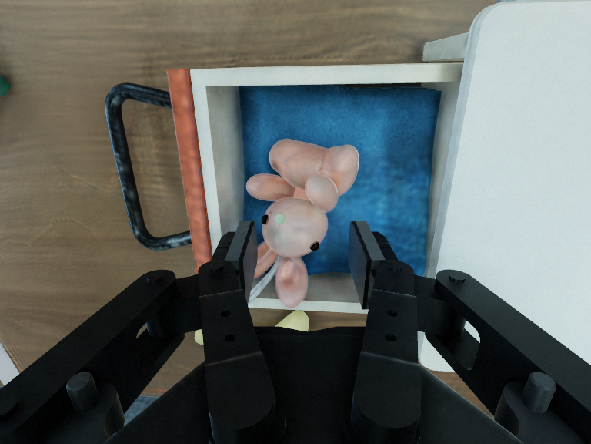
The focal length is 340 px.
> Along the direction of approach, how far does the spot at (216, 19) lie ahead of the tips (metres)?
0.094 metres
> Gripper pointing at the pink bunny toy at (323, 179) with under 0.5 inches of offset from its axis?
no
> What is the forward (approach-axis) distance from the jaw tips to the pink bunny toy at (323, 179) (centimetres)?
0.5 centimetres
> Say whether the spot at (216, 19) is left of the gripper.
yes
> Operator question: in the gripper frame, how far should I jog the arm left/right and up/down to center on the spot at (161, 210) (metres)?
0.103 metres to the left / 0.024 metres down
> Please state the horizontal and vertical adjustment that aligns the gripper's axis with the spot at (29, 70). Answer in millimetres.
177 millimetres to the left / 71 millimetres up
